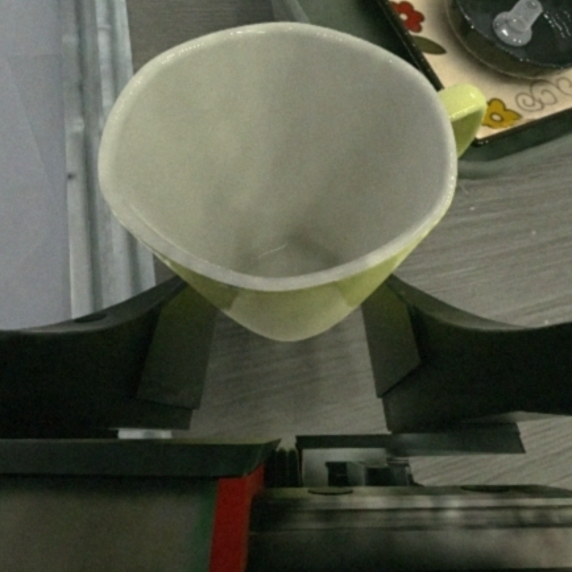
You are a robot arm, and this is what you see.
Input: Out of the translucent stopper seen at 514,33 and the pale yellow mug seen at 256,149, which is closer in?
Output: pale yellow mug
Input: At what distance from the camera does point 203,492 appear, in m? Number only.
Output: 0.030
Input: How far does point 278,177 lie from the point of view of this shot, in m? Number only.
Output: 0.127
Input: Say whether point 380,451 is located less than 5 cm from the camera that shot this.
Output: no
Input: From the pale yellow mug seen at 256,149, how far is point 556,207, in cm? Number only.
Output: 27.3
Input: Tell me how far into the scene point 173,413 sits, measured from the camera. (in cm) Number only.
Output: 10.6
